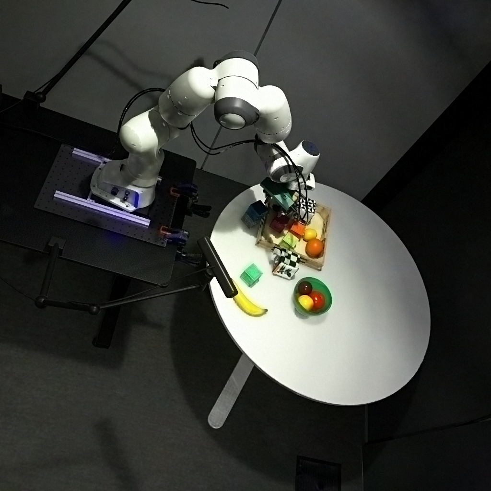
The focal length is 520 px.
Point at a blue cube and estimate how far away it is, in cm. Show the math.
Pixel: (255, 208)
Opposite edges: (249, 216), (264, 204)
Size in pixels = √((264 − 249)² + (216 − 204)²) = 19 px
Physical size ≈ 7.4 cm
Distance = focal length × physical size / size in pixels = 520 × 7.4 / 19 = 202.5 cm
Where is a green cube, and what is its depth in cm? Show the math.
Pixel: (250, 277)
Opposite edges: (244, 282), (258, 268)
Size in pixels = √((258 − 244)² + (282 − 268)²) = 20 px
Physical size ≈ 7.5 cm
Distance = focal length × physical size / size in pixels = 520 × 7.5 / 20 = 195.0 cm
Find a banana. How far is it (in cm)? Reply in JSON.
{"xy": [245, 307], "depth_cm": 186.1}
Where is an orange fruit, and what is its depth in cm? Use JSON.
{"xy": [311, 247], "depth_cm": 207.9}
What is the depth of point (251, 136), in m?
2.859
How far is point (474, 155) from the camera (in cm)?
248.7
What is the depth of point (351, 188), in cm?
310.6
